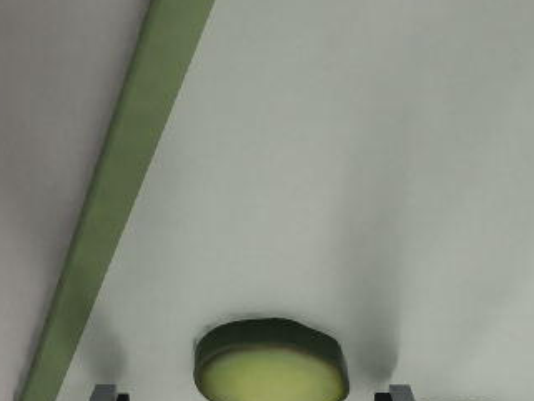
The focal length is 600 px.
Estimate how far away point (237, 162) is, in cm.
9.1
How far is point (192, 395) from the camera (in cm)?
13.3
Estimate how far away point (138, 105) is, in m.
0.086
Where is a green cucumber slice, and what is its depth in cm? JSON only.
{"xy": [255, 363], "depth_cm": 11.7}
